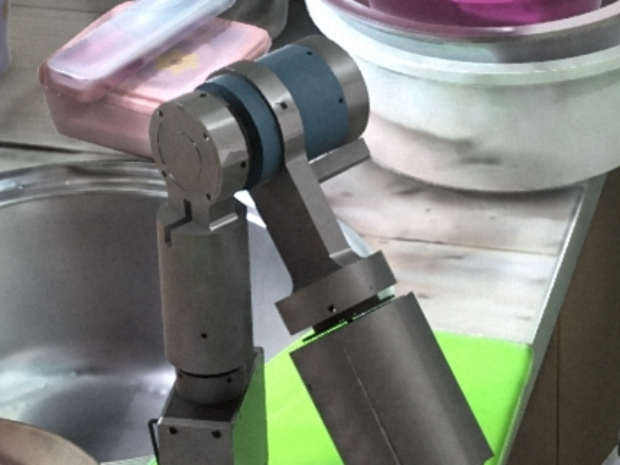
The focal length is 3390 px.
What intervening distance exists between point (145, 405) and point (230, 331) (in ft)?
2.79

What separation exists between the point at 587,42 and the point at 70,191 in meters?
0.41

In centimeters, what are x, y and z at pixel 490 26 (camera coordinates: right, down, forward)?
(13.4, -15.2, 250.6)

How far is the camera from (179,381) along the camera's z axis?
1.77 meters

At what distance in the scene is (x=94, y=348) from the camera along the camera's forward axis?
8.615 feet

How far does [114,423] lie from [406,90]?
1.107ft

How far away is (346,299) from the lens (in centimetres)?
170.4

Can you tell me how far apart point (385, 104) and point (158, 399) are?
28.6 centimetres

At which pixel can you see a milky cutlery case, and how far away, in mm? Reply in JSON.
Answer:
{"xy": [94, 61], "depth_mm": 2588}

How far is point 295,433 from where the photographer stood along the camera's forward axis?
7.437 ft

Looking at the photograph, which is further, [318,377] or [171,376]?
[171,376]

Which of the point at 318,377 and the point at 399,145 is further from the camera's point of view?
the point at 399,145

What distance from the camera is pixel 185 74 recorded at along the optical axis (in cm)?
261.3

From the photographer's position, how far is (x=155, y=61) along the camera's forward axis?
263.2 cm

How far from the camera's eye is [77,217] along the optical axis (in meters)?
2.58

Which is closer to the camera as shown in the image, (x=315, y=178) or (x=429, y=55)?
(x=315, y=178)

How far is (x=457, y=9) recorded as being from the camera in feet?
8.20

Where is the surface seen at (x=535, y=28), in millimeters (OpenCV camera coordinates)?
(164, -149, 2462)
